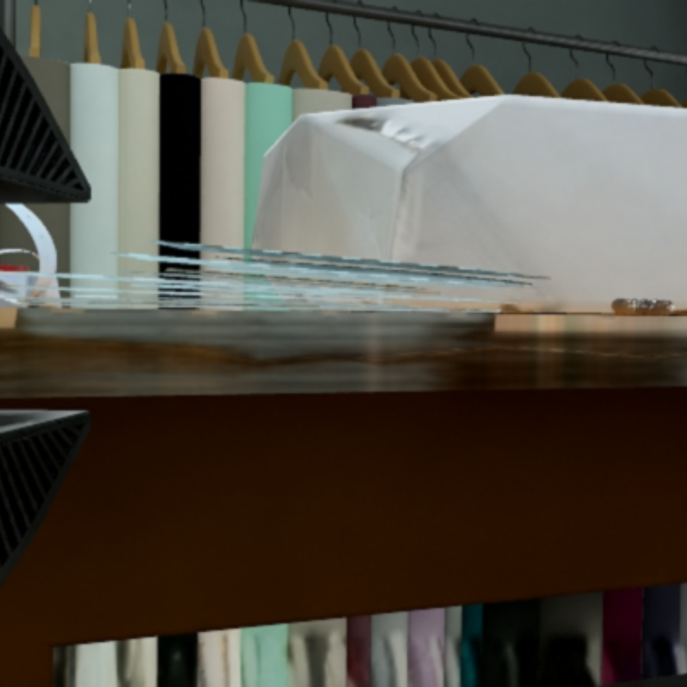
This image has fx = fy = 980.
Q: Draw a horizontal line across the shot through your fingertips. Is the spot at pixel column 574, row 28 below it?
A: No.
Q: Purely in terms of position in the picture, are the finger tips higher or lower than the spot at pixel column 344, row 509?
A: The finger tips are higher in the picture.
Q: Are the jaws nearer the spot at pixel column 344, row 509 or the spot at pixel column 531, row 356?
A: The spot at pixel column 531, row 356 is the closer one.
